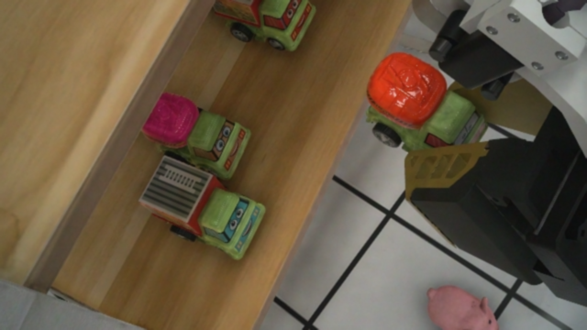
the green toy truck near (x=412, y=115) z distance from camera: 26.9 centimeters
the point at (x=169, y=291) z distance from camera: 33.7 centimeters
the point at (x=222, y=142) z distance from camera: 33.8 centimeters
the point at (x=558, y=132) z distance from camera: 20.4 centimeters
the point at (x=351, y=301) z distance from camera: 47.8 centimeters
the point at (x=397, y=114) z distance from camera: 27.2 centimeters
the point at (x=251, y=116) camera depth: 36.6 centimeters
